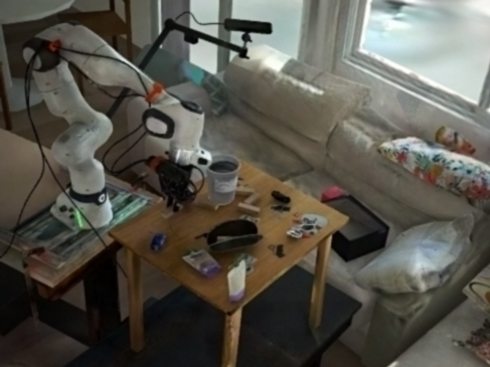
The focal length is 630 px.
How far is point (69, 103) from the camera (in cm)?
201.7
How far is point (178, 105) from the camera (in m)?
1.86
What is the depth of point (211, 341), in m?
2.35
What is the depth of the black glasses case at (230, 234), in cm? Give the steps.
Physical span ≈ 16.5 cm
Endpoints: (206, 241), (257, 228)
Span in the image = sqrt((257 - 206)^2 + (241 - 228)^2) = 53 px
Depth = focal length * physical span / span in the image = 630 * 16.5 / 53 = 196.1 cm
